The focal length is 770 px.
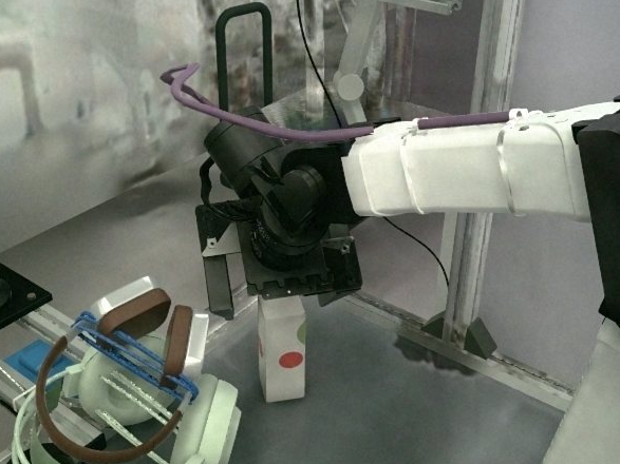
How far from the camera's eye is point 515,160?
43.4 cm

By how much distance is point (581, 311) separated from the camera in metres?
0.84

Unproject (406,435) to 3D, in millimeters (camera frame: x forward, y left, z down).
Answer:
(808, -100, 212)

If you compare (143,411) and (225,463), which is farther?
(143,411)

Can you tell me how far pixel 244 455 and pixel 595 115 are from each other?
517 mm

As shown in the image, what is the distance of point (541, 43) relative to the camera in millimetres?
743

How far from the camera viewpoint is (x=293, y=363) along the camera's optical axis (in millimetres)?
820

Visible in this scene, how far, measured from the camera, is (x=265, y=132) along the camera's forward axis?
50.9 cm

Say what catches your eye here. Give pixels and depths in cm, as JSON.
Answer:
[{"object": "carton", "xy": [287, 325], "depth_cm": 79.1}, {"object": "pale green headphones", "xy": [204, 459], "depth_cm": 68.8}, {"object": "brown headphones", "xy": [147, 297], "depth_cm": 69.1}]

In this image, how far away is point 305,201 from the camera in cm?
53.8

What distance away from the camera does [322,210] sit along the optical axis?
1.802ft

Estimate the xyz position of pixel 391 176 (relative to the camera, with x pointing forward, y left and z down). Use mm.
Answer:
(501, -53, -36)

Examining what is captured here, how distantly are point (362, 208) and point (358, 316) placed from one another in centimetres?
47.0

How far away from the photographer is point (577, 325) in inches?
33.55

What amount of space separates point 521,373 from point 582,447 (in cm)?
42.3

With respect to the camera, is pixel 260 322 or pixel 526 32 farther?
pixel 260 322

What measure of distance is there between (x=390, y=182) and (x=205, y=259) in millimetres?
263

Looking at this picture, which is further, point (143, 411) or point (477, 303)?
point (477, 303)
